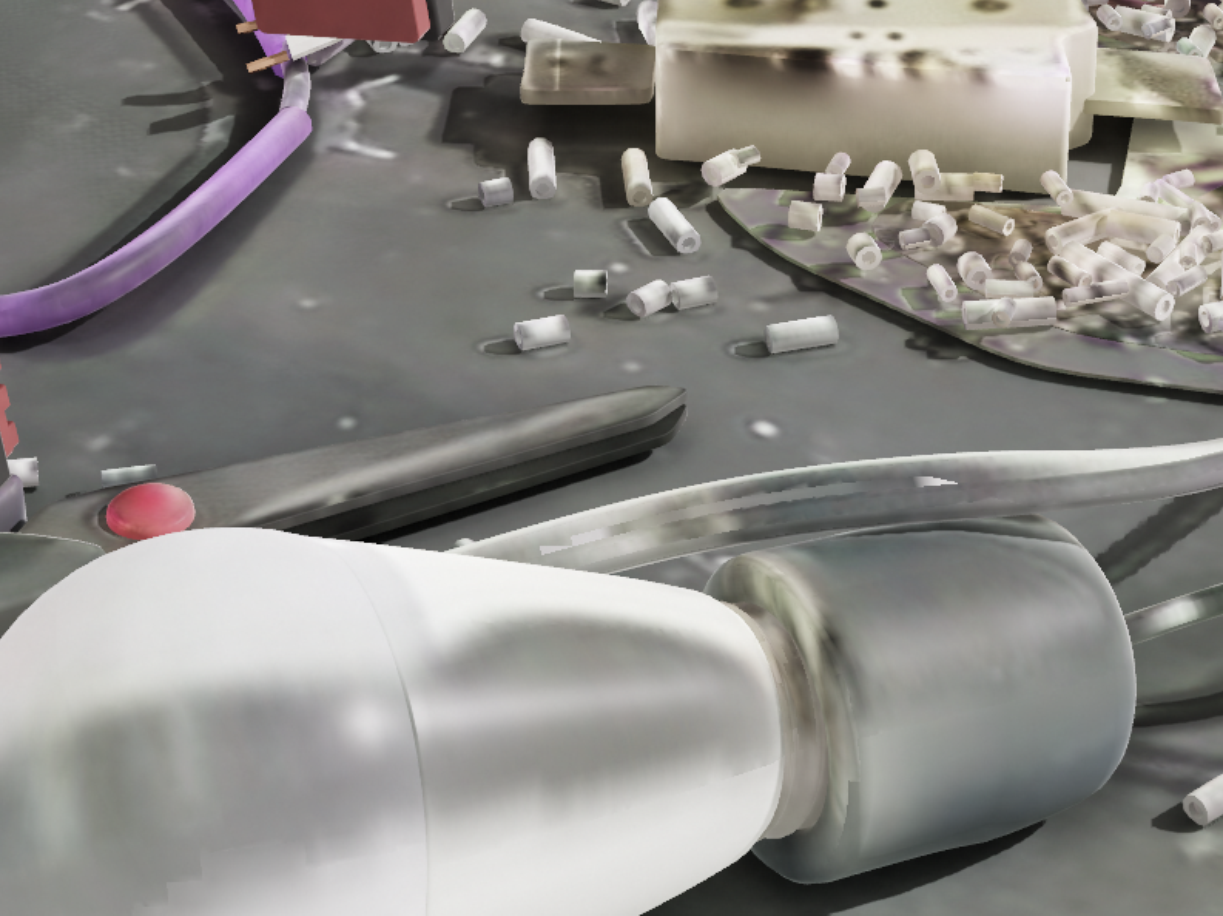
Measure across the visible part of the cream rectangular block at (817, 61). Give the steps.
True size ≈ 10.9 cm
Opposite edges: (562, 38), (1222, 98)
Size in the image = √((1222 − 562)² + (98 − 38)²) = 663 px
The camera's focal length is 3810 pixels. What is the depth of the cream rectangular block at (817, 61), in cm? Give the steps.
Distance = focal length × true size / size in the image = 3810 × 10.9 / 663 = 62.6 cm
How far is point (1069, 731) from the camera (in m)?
0.45
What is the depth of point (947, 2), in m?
0.61
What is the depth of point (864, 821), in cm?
43.4
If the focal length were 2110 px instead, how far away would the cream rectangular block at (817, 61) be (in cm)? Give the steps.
Distance = focal length × true size / size in the image = 2110 × 10.9 / 663 = 34.7 cm
